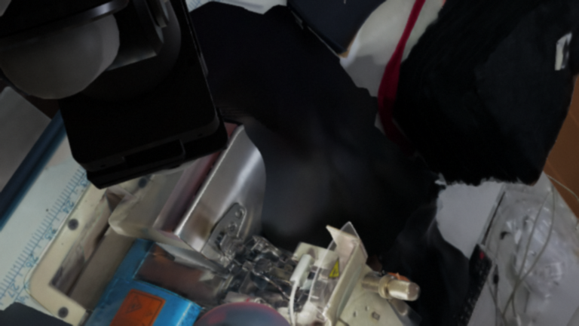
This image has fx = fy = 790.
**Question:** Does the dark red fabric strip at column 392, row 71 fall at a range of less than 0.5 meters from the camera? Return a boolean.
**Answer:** False

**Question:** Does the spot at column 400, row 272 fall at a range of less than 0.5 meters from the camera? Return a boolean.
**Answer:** False

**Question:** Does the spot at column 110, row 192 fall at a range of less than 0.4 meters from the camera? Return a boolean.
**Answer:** False

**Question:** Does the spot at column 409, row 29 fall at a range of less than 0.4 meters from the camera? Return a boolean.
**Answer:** False

